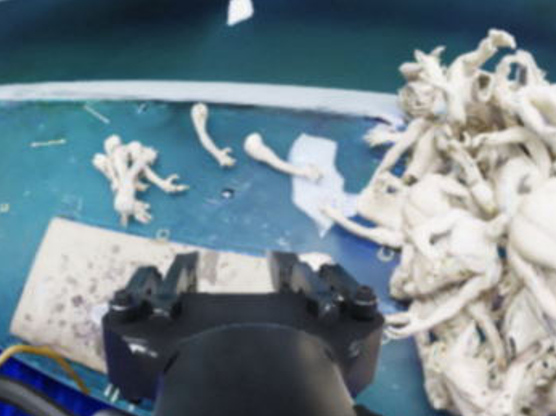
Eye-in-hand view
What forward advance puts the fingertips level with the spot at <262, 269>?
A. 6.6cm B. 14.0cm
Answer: B
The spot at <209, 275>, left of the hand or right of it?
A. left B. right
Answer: A
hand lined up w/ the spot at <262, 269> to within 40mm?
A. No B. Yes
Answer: A
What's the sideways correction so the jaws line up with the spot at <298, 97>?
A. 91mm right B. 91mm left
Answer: A
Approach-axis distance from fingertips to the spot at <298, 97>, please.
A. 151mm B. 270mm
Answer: B
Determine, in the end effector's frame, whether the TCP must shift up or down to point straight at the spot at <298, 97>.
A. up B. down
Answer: A
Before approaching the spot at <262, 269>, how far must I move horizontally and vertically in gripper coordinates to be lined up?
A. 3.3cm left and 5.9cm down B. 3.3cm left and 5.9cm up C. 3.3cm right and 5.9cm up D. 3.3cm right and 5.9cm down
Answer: D
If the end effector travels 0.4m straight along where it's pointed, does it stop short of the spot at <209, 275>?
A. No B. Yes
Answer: A
